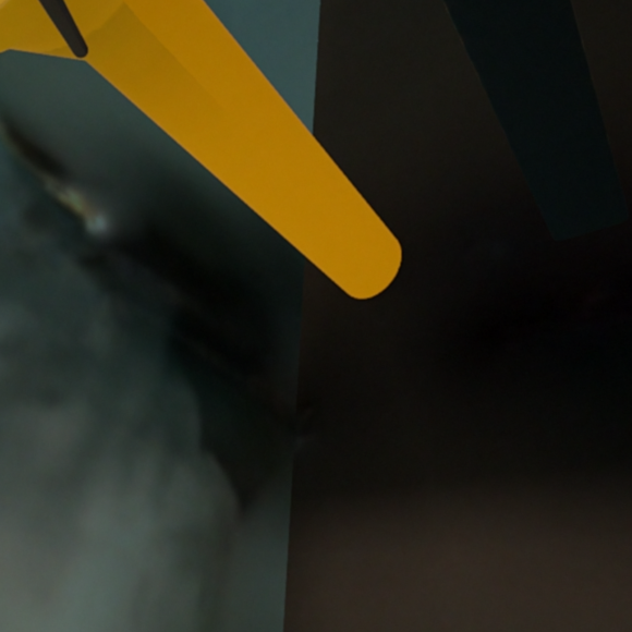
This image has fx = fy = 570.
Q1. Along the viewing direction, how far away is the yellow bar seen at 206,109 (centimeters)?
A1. roughly 28.3cm

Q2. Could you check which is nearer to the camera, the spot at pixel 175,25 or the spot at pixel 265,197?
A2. the spot at pixel 175,25

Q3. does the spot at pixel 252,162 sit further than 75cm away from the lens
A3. no

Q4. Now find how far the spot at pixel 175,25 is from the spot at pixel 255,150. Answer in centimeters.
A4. roughly 7.3cm

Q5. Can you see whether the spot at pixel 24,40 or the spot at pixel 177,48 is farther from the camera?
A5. the spot at pixel 177,48

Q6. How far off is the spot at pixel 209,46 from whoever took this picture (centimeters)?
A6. roughly 27.2cm

